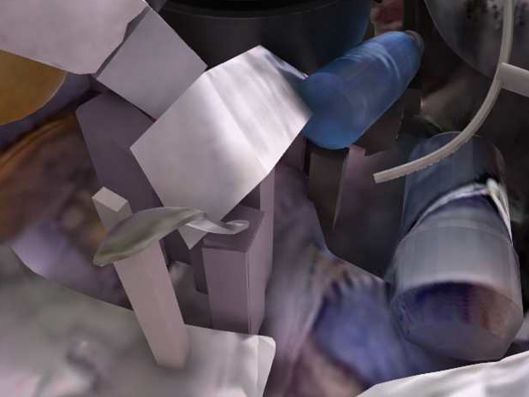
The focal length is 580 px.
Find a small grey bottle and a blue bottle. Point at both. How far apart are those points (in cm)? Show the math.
Small grey bottle: at (449, 201), depth ≈ 24.2 cm
Blue bottle: at (392, 59), depth ≈ 26.4 cm
Gap across the image ≈ 6.7 cm
Depth gap = 26.4 − 24.2 = 2.2 cm
Straight-line distance = √(gap across the image² + depth gap²) = √(6.7² + 2.2²) = 7.1 cm
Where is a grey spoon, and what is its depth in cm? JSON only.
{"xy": [148, 226], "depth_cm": 12.5}
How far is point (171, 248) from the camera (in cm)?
23.4
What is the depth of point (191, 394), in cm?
18.4
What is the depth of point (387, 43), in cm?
27.4
